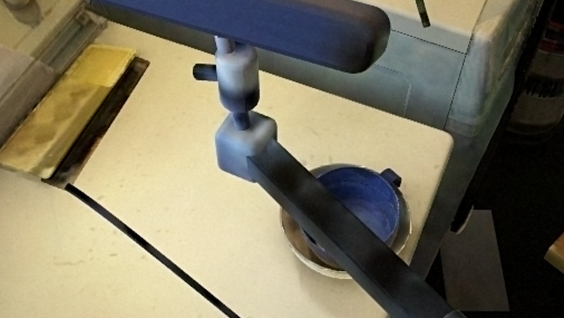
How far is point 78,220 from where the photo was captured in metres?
0.818

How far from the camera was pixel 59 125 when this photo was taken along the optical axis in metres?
0.889

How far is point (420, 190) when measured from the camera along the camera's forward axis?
0.849m

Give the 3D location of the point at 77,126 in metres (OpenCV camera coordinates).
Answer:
(-0.245, -0.039, 0.884)

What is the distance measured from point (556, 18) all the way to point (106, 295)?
1.317 metres

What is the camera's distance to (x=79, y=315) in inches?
29.54

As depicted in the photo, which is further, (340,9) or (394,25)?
(394,25)

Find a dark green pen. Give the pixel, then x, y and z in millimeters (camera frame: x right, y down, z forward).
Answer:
(425, 17), at (157, -155, 793)

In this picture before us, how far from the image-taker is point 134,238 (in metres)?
0.359

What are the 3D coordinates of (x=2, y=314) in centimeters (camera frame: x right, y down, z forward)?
(-28.4, 15.8, 75.0)

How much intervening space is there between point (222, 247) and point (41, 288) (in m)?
0.192

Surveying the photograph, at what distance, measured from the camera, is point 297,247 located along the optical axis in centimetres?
78.0

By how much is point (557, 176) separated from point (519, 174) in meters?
0.107

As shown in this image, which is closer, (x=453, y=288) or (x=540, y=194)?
(x=453, y=288)

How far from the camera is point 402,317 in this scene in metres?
0.391

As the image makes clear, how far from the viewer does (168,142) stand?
88.6 centimetres

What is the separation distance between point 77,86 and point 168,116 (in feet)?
0.411
